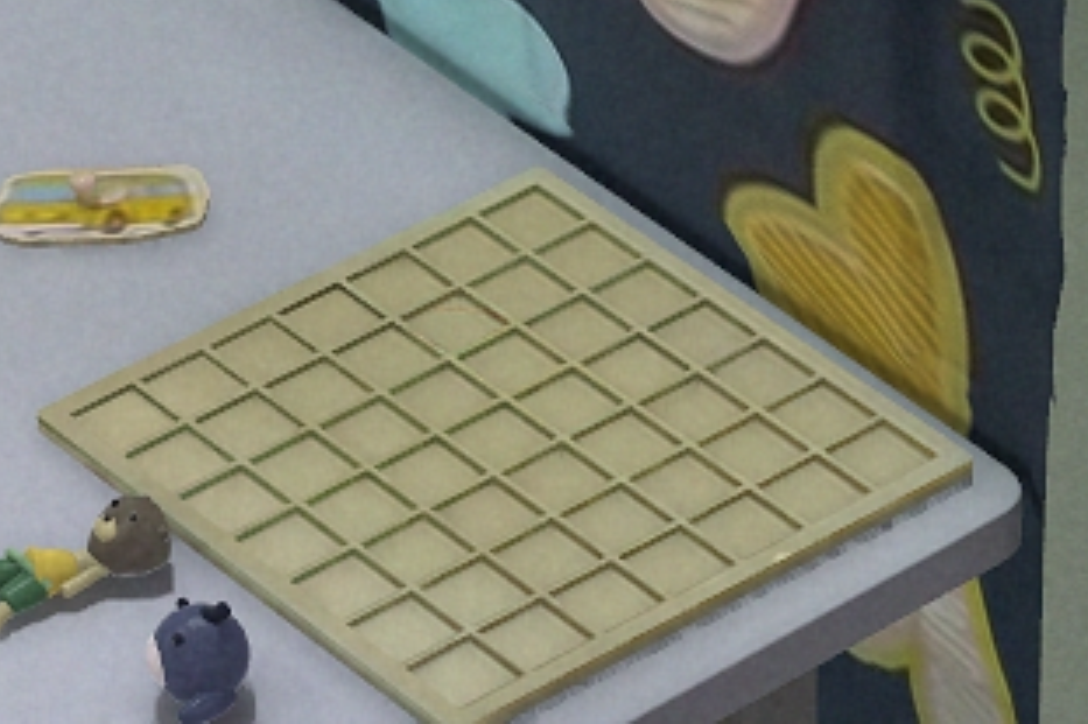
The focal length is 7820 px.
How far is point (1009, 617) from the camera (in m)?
2.559
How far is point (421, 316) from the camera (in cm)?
259.4
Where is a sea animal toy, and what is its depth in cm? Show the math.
Pixel: (201, 634)
Endpoints: (172, 612), (230, 706)
Size in pixels = sqrt((230 - 172)^2 + (706 - 612)^2) = 110 px
True size ≈ 3.4 cm
Depth = focal length * true size / size in pixels = 7820 * 3.4 / 110 = 241.7 cm
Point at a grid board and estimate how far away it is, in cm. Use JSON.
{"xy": [379, 463], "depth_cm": 252.3}
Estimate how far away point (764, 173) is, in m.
2.563
